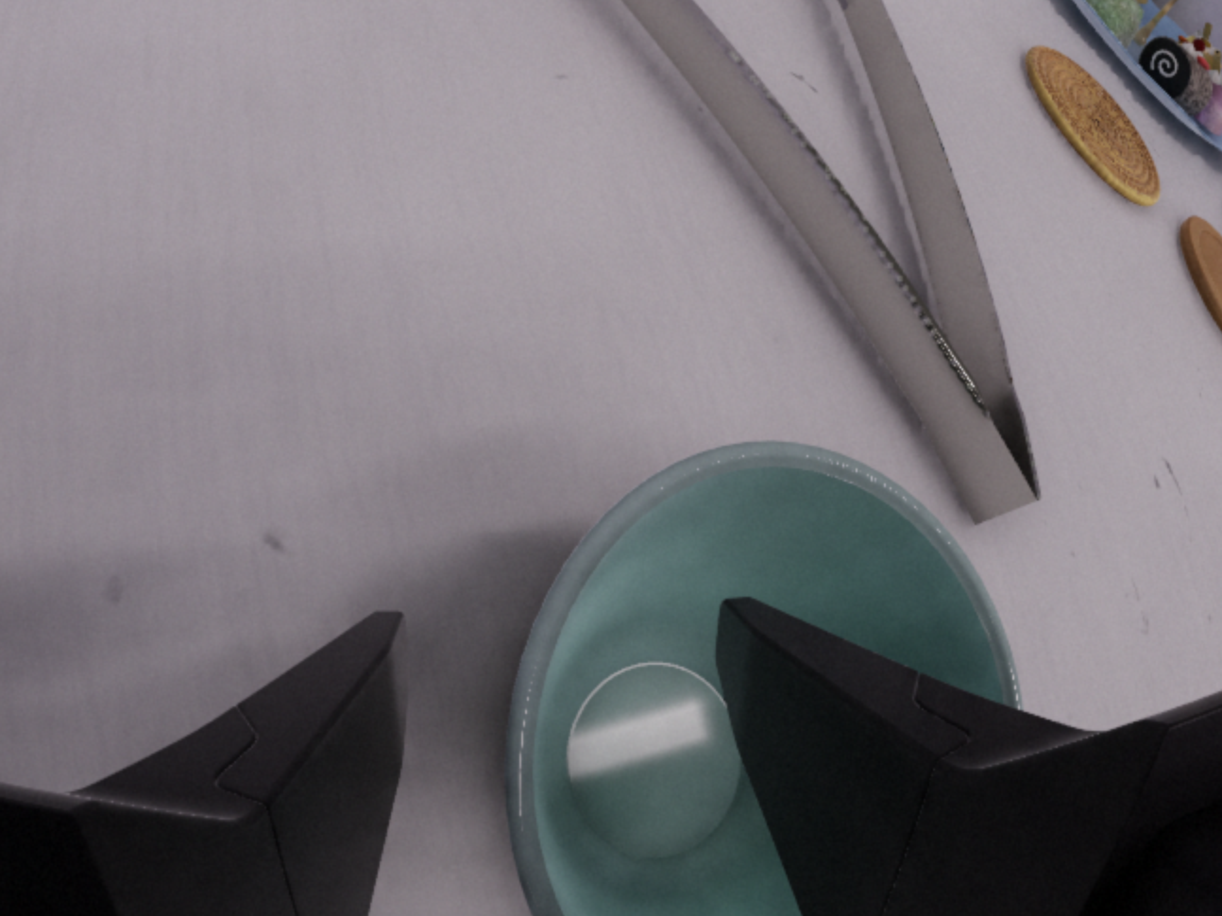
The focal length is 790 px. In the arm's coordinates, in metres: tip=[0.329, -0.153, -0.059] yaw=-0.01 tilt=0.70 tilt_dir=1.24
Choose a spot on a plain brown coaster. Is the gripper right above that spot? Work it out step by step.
Plain brown coaster: pixel (1198, 238)
Going straight down, the gripper lands at: (553, 647)
Gap right in the image ≈ 0.402 m
Gap up in the image ≈ 0.188 m
Image right, in the arm's axes = (cos(yaw), sin(yaw)) = (cos(-0.01), sin(-0.01)) = (1.000, -0.010)
Image up, in the arm's axes = (-sin(yaw), cos(yaw)) = (0.010, 1.000)
Move = gap right · image right + gap up · image up = 0.402 · (1.000, -0.010) + 0.188 · (0.010, 1.000) = (0.404, 0.184) m
Target = tip + move = (0.329, -0.153) + (0.404, 0.184) = (0.733, 0.031) m
Length of the move = √(0.404² + 0.184²) = 0.444 m
Lined up (within 0.02 m)? 0.444 ≥ 0.02, so no
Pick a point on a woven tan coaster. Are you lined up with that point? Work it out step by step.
Woven tan coaster: pixel (1077, 93)
Going straight down, the gripper lands at: (553, 647)
Gap right in the image ≈ 0.335 m
Gap up in the image ≈ 0.271 m
Image right, in the arm's axes = (cos(yaw), sin(yaw)) = (cos(-0.01), sin(-0.01)) = (1.000, -0.010)
Image up, in the arm's axes = (-sin(yaw), cos(yaw)) = (0.010, 1.000)
Move = gap right · image right + gap up · image up = 0.335 · (1.000, -0.010) + 0.271 · (0.010, 1.000) = (0.338, 0.268) m
Target = tip + move = (0.329, -0.153) + (0.338, 0.268) = (0.667, 0.115) m
Length of the move = √(0.338² + 0.268²) = 0.431 m
Lined up (within 0.02 m)? 0.431 ≥ 0.02, so no
